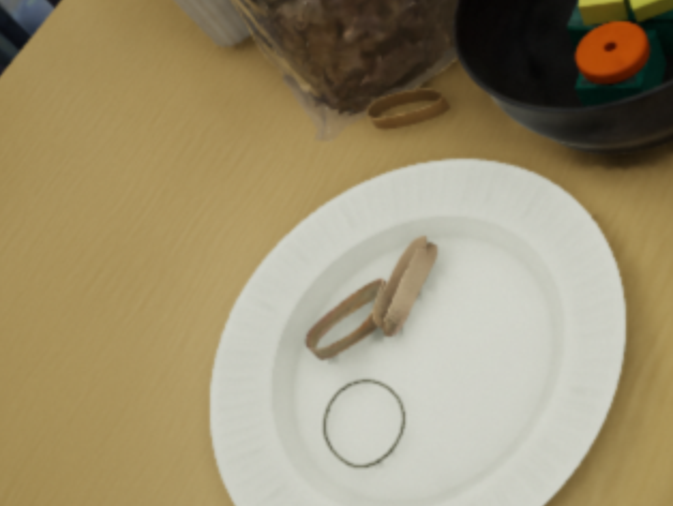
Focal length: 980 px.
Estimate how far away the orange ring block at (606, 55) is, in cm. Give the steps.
Physical size ~ 3.9 cm
Opposite edges: (577, 65), (649, 41)
Apparent size = sqrt((649 - 577)**2 + (65 - 41)**2) = 76 px
Distance from the camera = focal length * physical size / apparent size = 980 * 3.9 / 76 = 50.3 cm
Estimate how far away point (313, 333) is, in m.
0.523
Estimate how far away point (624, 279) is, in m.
0.486
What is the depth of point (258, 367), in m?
0.526
